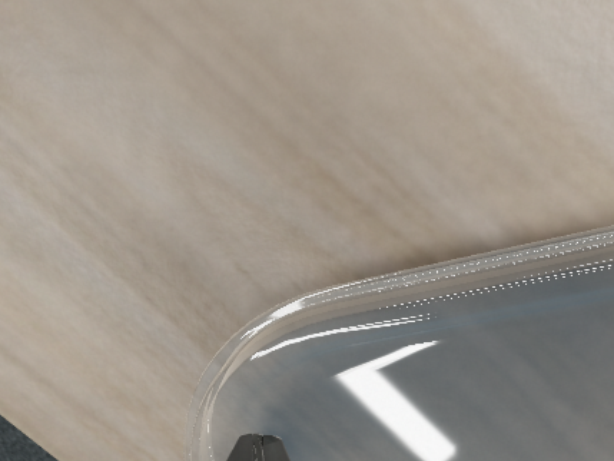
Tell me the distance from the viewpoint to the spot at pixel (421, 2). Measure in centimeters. 7.7 cm
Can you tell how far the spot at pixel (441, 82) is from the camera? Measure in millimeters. 80 mm
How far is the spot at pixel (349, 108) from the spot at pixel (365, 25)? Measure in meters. 0.011 m
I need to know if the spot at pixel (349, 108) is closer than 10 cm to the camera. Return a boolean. true
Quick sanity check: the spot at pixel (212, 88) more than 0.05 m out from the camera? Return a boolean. true
